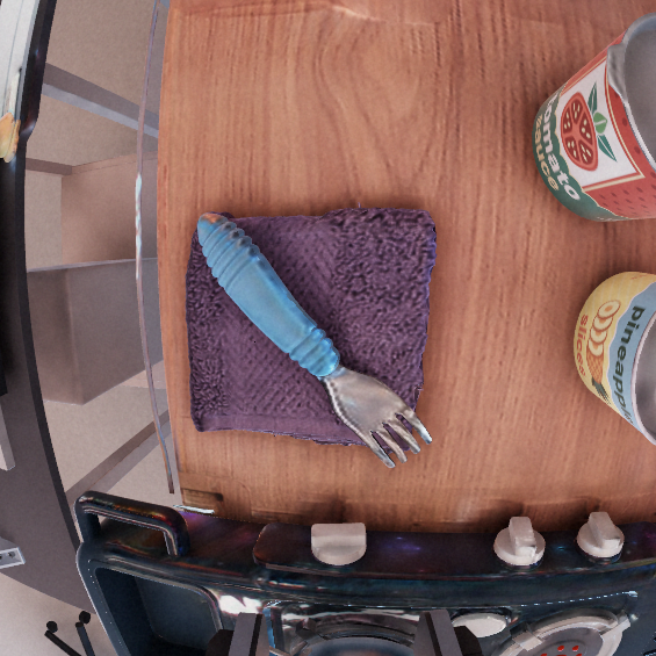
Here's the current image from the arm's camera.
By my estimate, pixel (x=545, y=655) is 0.158 meters from the camera.
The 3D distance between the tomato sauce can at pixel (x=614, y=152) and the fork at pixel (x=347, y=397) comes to 0.137 meters.
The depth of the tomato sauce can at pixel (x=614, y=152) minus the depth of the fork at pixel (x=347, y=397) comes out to -0.076 meters.
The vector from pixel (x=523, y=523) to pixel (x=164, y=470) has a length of 1.081 meters.
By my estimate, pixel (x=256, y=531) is 0.207 meters from the camera.
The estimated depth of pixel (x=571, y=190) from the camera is 0.145 meters.
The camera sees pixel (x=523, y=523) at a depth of 0.179 meters.
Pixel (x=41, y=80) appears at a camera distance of 0.197 meters.
